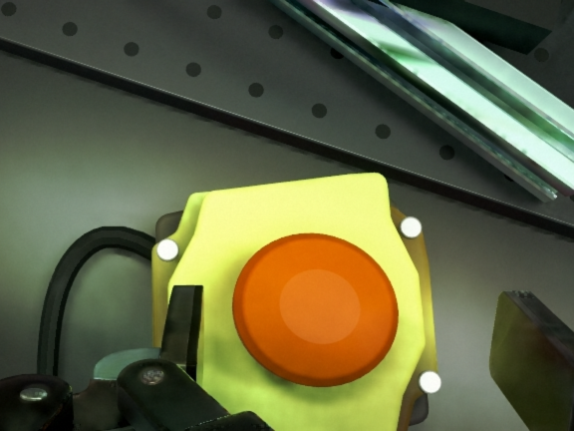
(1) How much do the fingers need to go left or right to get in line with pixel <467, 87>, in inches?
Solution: About 2.3 inches to the right, I think.
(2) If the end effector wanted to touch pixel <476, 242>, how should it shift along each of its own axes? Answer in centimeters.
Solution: Measured from the fingertips in the gripper frame, pixel <476, 242> lies 7.3 centimeters to the right, 1.6 centimeters down and 10.2 centimeters forward.
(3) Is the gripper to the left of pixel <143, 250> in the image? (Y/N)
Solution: N.
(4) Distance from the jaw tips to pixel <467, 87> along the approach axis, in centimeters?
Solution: Estimated 9.1 centimeters.
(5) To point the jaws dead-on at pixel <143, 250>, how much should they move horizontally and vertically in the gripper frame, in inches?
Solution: It's 2.1 inches to the left and 0.5 inches down in the gripper's frame.
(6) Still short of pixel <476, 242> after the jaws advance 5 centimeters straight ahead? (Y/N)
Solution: Y.
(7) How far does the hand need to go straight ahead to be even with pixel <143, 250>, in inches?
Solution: Close to 3.4 inches.
